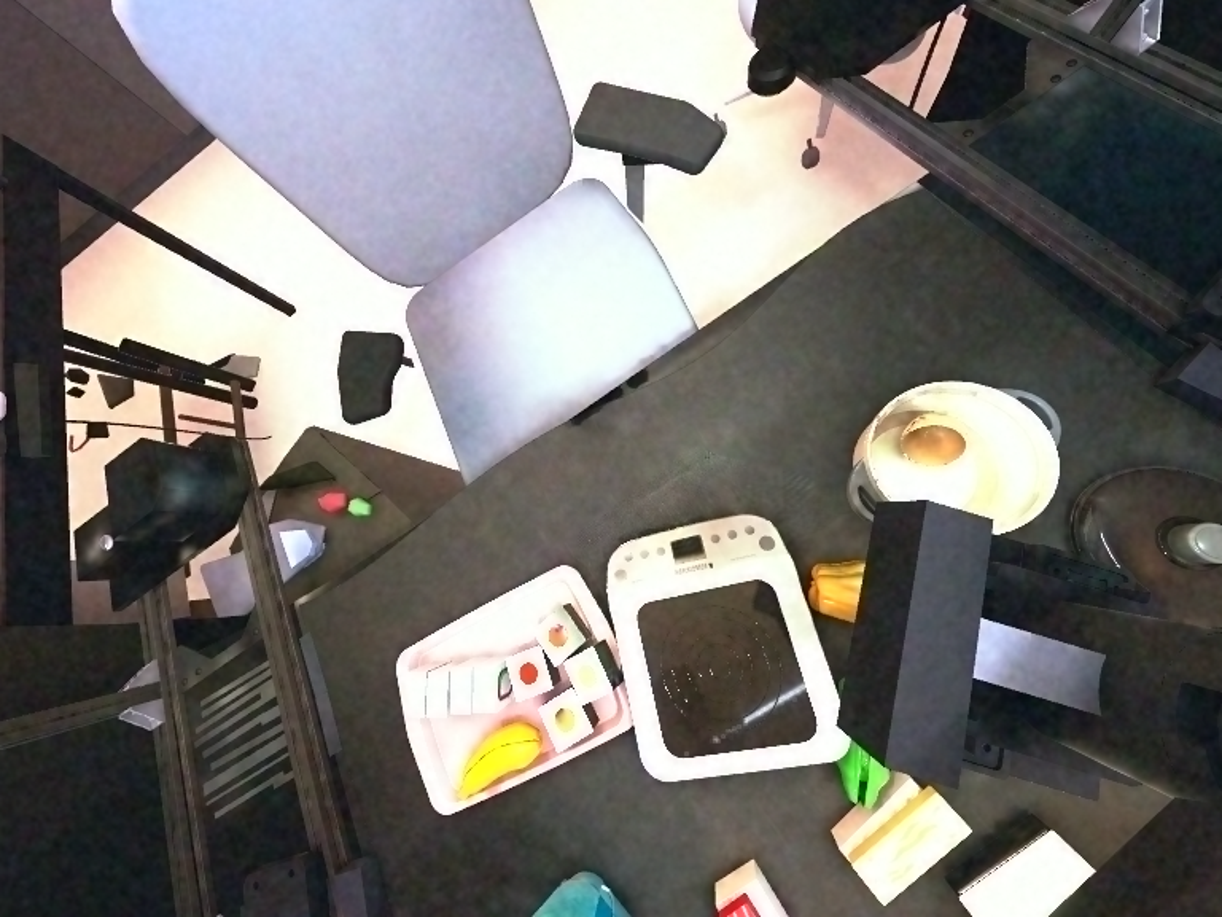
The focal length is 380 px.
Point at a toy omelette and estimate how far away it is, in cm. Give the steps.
Position in the image: (926, 846)
Opposite edges: (864, 881), (951, 807)
Apparent size = √((951 - 864)² + (881 - 807)²) = 114 px
Physical size ≈ 7.5 cm
Distance = focal length · physical size / apparent size = 380 · 7.5 / 114 = 25.0 cm
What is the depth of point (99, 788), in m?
0.404
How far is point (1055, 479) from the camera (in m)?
0.254
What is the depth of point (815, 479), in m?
0.342
